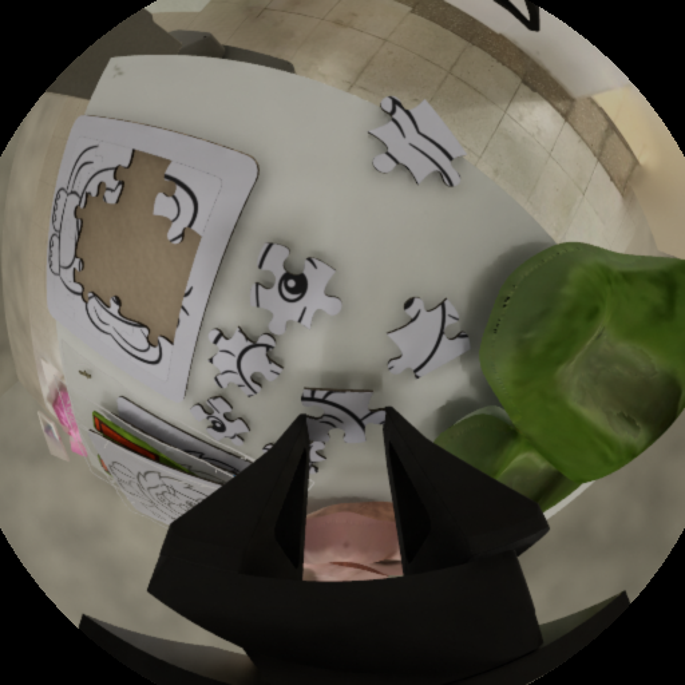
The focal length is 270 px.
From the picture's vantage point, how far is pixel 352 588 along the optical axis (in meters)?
0.03

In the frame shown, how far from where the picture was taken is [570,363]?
2.72 inches

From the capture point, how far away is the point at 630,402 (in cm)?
6.1

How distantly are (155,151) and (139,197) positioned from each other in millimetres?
21

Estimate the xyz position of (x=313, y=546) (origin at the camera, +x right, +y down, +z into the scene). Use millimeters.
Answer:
(-18, 125, 131)

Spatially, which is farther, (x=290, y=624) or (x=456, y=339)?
(x=456, y=339)

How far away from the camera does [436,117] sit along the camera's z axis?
68 millimetres

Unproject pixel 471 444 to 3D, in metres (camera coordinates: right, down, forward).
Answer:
(0.055, 0.044, 0.100)

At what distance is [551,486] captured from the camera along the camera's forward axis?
0.12m

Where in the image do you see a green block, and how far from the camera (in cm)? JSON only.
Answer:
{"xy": [590, 404], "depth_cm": 7.4}

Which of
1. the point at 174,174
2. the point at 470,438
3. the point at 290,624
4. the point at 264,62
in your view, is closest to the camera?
the point at 290,624

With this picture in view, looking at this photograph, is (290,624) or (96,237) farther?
(96,237)

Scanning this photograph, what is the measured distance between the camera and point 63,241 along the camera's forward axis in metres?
0.08

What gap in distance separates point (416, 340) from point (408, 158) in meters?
0.07

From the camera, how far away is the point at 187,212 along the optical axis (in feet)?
0.28

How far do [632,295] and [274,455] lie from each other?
0.470 feet

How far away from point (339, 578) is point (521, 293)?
0.28 meters

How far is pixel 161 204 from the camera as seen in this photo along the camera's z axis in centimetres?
8.2
